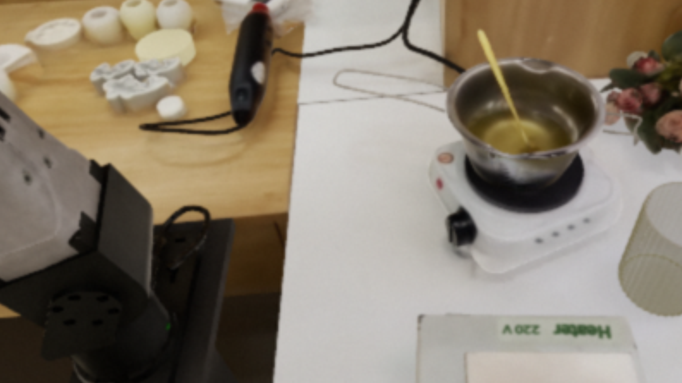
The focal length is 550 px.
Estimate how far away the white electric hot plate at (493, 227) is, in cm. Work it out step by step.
True size ≈ 14.7 cm
Opposite edges: (441, 206), (621, 210)
Apparent size = √((621 − 441)² + (210 − 206)²) = 180 px
Distance = focal length × true size ÷ apparent size = 550 × 14.7 ÷ 180 = 44.9 cm
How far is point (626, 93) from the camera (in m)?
0.526
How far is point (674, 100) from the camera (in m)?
0.516
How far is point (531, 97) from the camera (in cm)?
47.6
